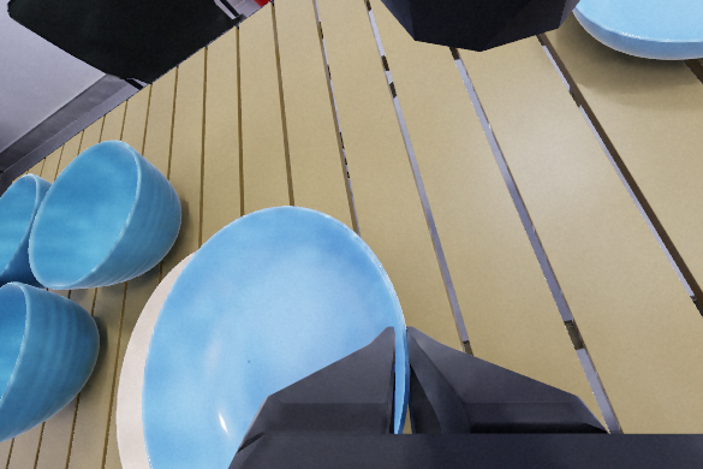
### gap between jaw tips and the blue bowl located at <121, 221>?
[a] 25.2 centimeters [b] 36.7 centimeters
[b]

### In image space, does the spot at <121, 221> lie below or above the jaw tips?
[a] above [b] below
[a]

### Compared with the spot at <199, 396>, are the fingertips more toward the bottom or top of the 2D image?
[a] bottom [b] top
[b]

